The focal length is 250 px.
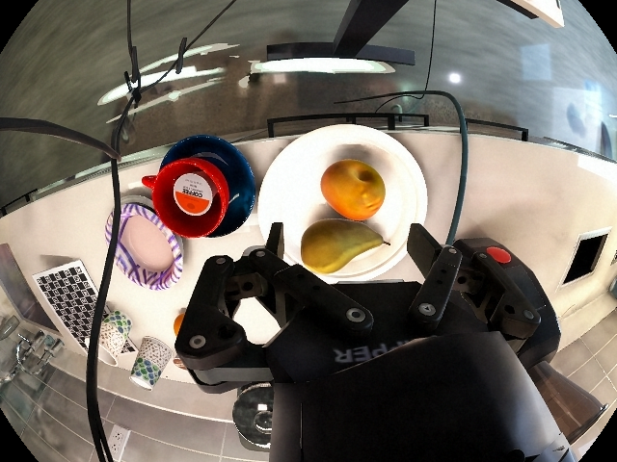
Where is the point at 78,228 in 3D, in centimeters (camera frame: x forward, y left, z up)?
(32.8, 44.7, 0.5)

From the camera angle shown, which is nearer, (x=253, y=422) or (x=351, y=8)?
(x=253, y=422)

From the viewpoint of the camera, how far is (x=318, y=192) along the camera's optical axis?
31.0 cm

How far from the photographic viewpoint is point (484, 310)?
97 millimetres

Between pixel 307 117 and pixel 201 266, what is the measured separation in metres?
0.29

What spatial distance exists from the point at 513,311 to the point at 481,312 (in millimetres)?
29

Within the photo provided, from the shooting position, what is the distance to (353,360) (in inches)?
2.51

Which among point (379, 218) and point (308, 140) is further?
point (379, 218)

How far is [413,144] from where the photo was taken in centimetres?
28.2

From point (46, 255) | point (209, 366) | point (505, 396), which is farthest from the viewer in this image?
point (46, 255)

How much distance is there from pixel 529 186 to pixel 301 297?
460 millimetres

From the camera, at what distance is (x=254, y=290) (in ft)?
0.38

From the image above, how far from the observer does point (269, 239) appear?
133 millimetres

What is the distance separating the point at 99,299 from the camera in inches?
3.04

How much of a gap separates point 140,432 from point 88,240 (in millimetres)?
534

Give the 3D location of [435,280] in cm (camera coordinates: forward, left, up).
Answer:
(8.7, -5.1, -2.0)

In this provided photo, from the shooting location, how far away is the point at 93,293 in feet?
1.28

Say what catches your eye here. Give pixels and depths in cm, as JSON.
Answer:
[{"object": "pear", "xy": [339, 239], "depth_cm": 28.2}, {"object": "coffee pod", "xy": [185, 190], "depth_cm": 24.7}, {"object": "power cable", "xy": [449, 239], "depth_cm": 25.5}, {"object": "fruit", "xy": [362, 195], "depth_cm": 24.0}]
